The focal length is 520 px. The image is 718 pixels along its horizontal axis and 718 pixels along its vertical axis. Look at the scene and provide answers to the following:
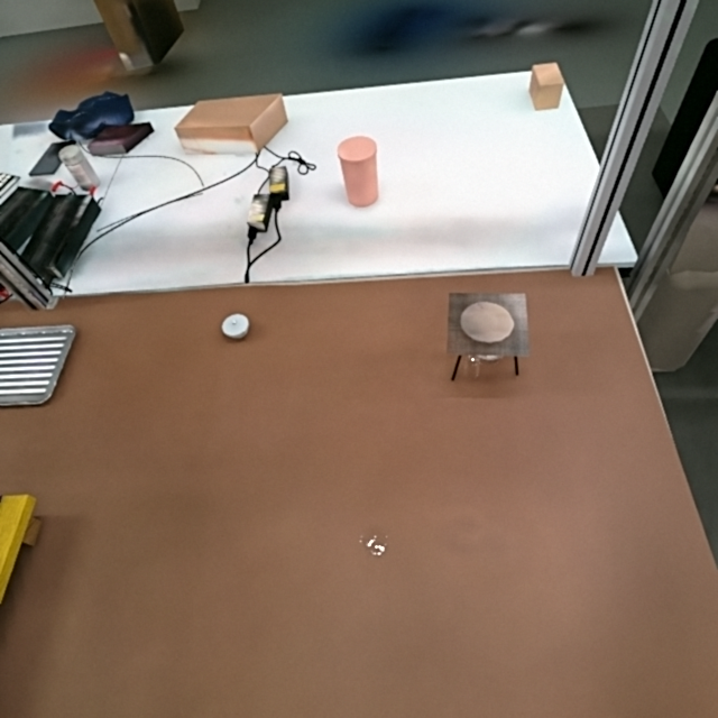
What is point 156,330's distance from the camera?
106.0 centimetres

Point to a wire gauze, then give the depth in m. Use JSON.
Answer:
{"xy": [470, 337], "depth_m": 0.820}

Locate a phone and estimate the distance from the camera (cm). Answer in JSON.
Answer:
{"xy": [52, 153], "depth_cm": 145.2}

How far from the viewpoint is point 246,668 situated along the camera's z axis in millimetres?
708

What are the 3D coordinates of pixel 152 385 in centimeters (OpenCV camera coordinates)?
(-39.6, 5.0, 98.5)

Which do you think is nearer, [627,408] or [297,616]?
[297,616]

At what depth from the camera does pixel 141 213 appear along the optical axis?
4.167ft

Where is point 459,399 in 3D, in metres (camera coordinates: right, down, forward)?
(0.175, 0.071, 0.896)

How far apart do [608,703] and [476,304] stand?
574 millimetres

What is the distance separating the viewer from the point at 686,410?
159.4 centimetres

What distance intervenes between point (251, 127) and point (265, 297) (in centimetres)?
51.4

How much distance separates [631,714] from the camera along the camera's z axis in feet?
2.082

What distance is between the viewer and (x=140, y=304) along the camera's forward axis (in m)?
1.105

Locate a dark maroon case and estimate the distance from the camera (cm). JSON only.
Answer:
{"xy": [117, 143], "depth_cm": 140.5}

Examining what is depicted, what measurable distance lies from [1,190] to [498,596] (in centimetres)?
155.0

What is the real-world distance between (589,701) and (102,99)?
178.9 centimetres

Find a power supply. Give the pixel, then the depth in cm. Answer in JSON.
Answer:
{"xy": [56, 257], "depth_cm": 116.4}

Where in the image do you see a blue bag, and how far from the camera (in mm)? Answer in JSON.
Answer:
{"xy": [118, 107], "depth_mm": 1483}

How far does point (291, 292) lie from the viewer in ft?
3.530

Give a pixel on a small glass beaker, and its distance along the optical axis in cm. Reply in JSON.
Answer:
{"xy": [370, 543], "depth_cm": 77.8}

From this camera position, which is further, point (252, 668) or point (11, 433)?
point (11, 433)

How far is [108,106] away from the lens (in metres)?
1.478

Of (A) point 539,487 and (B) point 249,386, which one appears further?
(B) point 249,386
